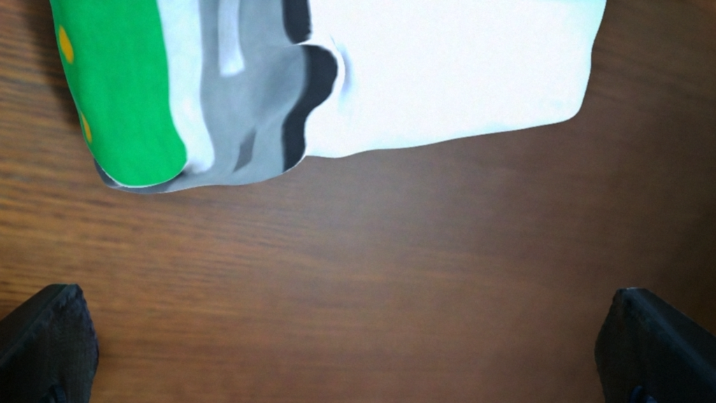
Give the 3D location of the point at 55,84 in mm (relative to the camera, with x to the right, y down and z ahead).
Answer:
(-75, -29, 189)

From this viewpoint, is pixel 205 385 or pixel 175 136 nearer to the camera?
pixel 175 136

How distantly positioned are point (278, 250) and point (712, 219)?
200 millimetres

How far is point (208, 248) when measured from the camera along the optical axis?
0.773 ft

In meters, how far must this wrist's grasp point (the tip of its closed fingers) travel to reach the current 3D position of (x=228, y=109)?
0.078

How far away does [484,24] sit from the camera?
0.589 ft

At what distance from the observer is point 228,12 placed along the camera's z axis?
0.157m

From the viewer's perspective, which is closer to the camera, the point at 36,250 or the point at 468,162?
the point at 36,250

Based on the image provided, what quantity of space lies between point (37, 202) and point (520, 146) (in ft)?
0.508

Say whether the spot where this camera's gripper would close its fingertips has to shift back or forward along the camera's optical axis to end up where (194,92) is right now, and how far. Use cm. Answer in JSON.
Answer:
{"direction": "forward", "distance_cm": 6.0}

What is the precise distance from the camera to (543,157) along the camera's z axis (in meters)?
0.270

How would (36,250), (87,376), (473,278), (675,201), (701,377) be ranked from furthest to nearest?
(675,201) → (473,278) → (36,250) → (87,376) → (701,377)

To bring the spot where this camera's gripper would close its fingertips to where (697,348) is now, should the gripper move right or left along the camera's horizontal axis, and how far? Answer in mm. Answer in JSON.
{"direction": "right", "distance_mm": 39}

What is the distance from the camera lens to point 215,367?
26.7 cm

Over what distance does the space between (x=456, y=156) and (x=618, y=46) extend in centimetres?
6.5

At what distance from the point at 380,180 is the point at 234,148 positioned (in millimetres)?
80

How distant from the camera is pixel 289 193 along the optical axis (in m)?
0.236

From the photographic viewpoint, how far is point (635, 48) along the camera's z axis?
257 mm

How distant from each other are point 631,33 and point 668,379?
192 mm

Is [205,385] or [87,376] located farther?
[205,385]

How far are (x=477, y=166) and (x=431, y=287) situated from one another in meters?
0.053

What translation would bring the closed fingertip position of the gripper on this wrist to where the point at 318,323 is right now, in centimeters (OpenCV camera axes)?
(-1.3, 2.7, 16.8)

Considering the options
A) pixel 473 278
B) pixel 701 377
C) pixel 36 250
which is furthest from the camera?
pixel 473 278

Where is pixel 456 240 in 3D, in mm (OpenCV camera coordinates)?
(36, 14, 277)

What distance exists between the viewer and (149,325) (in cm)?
24.4

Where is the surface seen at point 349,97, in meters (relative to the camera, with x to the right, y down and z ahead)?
(-0.002, -0.025, 0.181)

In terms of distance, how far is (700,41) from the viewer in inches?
10.53
